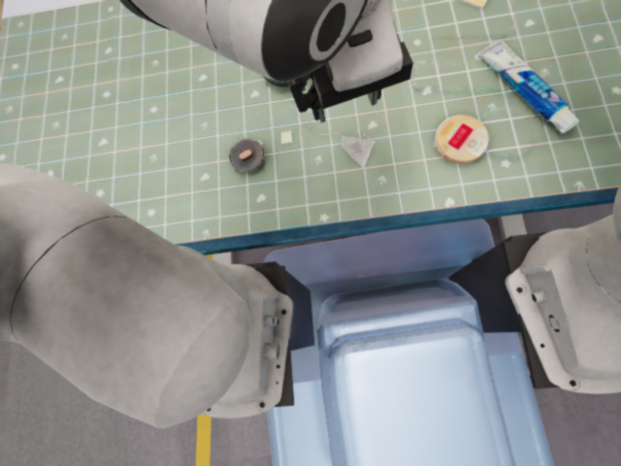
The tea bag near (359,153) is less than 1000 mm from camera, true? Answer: yes
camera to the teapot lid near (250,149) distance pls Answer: ~658 mm
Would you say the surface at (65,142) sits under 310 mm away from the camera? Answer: no
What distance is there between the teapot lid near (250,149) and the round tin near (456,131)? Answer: ~335 mm
